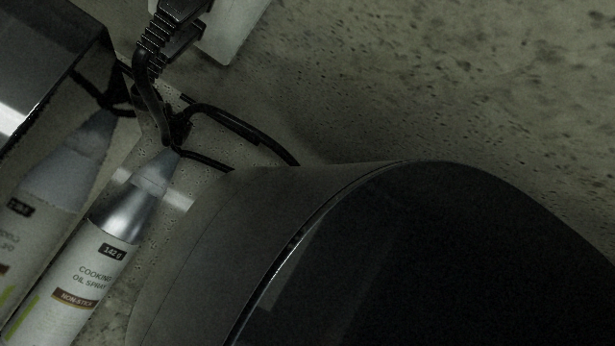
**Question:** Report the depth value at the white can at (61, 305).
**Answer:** around 11.7 inches

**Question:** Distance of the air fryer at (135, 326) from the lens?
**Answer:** around 11.0 inches

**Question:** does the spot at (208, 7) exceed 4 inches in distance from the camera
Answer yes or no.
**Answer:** yes

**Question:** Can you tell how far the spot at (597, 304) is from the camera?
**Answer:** around 7.1 inches

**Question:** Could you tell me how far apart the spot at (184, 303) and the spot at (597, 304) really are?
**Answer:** around 8.4 inches

